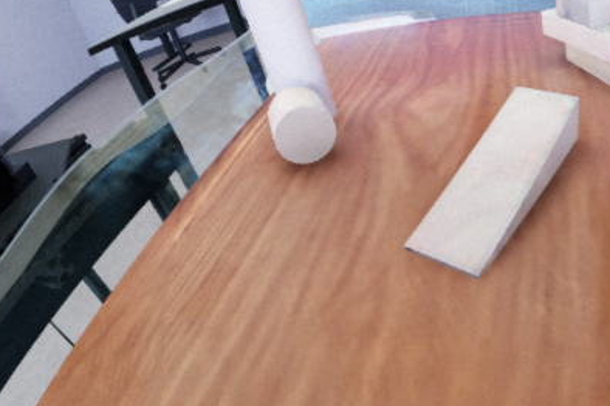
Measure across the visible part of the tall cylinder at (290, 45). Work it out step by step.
Actual size ≈ 2.9 cm
Edges: (261, 56), (314, 38)
Size in pixels = √((314 - 261)² + (56 - 38)²) = 56 px
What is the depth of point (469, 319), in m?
0.120
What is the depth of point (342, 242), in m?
0.161
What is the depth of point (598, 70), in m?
0.198
